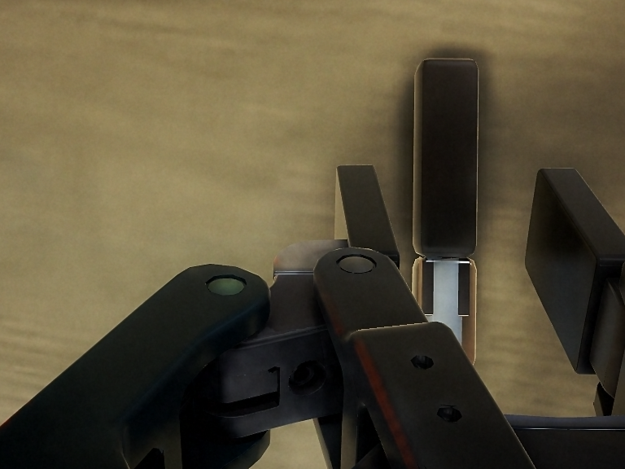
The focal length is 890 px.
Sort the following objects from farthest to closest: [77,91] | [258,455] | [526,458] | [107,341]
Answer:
[77,91]
[258,455]
[107,341]
[526,458]

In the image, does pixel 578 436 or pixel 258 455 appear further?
pixel 258 455

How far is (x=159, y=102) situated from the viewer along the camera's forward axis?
194 mm

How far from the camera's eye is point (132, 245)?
0.637 feet

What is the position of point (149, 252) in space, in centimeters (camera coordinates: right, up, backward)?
(-3.6, -0.4, -19.4)

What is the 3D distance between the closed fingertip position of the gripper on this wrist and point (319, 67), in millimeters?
47

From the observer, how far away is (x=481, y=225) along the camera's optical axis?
0.643 feet

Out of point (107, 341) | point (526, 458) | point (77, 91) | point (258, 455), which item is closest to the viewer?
point (526, 458)

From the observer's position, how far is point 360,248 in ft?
0.422

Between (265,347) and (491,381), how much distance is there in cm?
9.3

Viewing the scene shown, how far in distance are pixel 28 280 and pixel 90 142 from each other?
3.3 centimetres

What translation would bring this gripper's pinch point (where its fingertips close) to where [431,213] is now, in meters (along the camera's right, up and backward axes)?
(-0.002, 0.000, -0.012)

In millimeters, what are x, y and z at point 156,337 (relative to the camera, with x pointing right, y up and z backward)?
(-19, -12, -107)

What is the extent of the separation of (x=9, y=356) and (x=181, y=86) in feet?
0.231

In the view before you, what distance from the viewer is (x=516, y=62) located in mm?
195

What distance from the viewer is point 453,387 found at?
93mm

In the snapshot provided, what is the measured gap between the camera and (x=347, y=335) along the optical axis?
0.108 metres

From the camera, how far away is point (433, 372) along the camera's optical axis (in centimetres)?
9.5

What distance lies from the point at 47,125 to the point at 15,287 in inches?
1.42

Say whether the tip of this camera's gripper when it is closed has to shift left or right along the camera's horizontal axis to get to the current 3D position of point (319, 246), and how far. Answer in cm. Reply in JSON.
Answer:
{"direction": "left", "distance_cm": 2.6}

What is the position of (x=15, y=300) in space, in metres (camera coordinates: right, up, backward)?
(-0.066, -0.014, -0.194)

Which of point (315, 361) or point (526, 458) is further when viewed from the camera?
point (315, 361)

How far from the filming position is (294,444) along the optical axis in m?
0.196

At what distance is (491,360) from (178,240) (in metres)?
0.074

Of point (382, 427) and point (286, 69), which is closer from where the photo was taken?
point (382, 427)

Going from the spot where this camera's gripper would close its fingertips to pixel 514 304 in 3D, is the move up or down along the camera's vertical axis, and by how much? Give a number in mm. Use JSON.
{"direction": "down", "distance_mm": 20}

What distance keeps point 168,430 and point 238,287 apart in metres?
0.023
